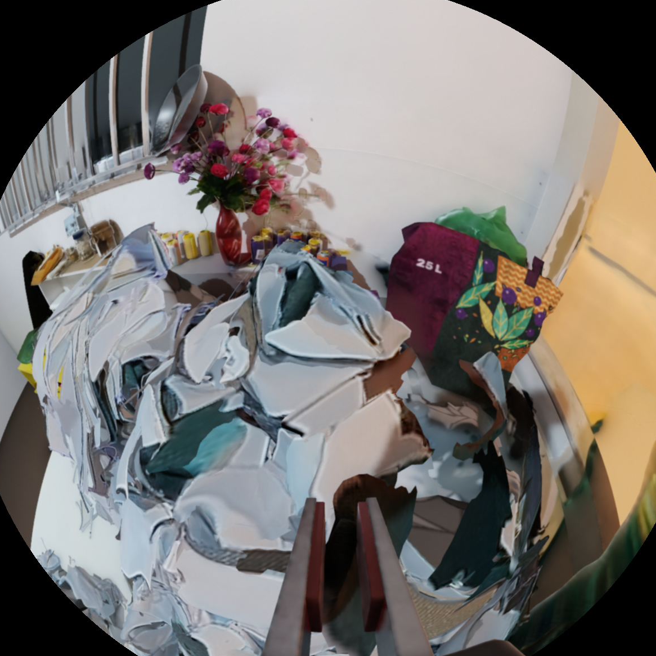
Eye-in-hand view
Question: How far is the light grey fabric scrap at [250, 598] displaced sideways from the gripper fingers?
Answer: left: 7.1 cm

Question: Would a 3 cm advance of the TCP along its approach vector fall short of the light grey fabric scrap at [250, 598]? Write 1 for yes and 0 for no.
Answer: 1

Question: How much up or down, in gripper terms, separates the jaws' aim from the light grey fabric scrap at [250, 598]?
Answer: down: 14.1 cm

